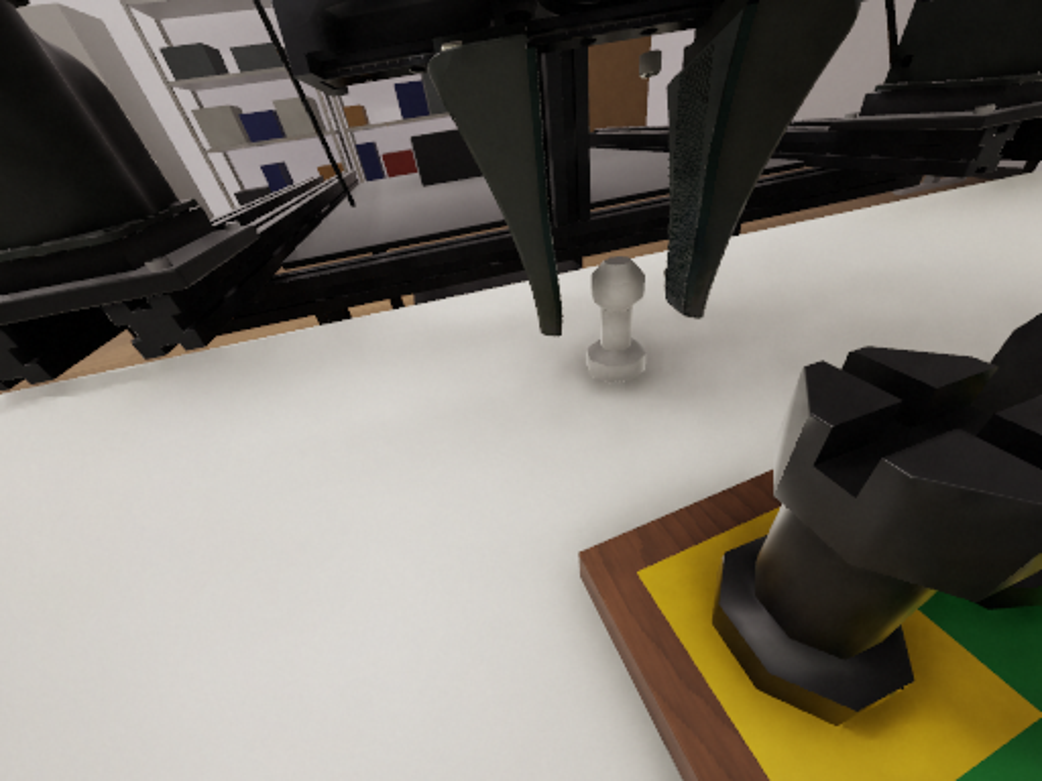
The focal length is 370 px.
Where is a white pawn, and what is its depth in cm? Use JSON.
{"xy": [609, 279], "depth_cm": 11.4}
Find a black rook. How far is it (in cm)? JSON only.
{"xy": [904, 497], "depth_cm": 2.8}
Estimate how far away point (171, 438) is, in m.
0.141
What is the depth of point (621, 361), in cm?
12.8
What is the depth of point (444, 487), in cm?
10.4
